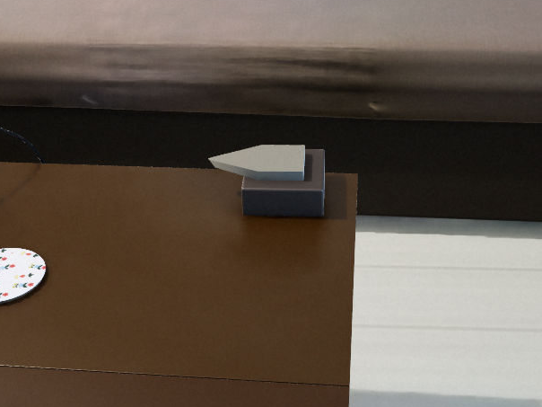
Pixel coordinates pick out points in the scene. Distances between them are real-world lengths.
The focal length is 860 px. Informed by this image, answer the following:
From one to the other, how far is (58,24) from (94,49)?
10.6 cm

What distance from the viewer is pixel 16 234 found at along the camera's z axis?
3.393 ft

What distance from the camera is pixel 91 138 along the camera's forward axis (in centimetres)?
165.1

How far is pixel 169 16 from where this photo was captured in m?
1.584

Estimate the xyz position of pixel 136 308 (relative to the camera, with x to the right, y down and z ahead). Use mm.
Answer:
(-142, 111, 914)

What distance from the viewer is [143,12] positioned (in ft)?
5.266

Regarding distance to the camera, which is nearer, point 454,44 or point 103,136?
point 454,44

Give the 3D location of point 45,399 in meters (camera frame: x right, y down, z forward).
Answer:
(-0.211, 0.183, 0.807)

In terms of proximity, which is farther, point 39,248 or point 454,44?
point 454,44

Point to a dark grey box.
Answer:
(299, 193)

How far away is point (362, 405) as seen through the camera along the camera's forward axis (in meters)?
1.328

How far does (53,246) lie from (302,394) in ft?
1.231

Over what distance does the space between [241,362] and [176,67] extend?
2.592 feet

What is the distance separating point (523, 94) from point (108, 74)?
2.375ft

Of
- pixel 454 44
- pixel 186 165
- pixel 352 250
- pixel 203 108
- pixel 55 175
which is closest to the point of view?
pixel 352 250

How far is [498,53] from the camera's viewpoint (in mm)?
1447

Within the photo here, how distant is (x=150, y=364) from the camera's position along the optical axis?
84.3cm

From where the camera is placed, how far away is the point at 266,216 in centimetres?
105.5

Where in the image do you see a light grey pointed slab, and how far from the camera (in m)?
(258, 160), 1.063 m
